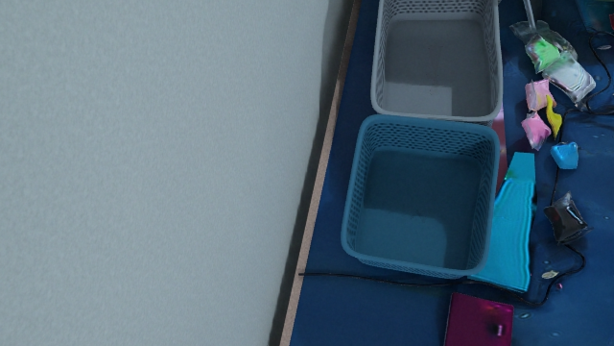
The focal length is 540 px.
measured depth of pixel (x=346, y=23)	114.6 centimeters
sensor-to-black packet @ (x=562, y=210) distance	79.9 centimeters
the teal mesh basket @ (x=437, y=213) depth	84.9 centimeters
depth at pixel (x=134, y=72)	37.3 centimeters
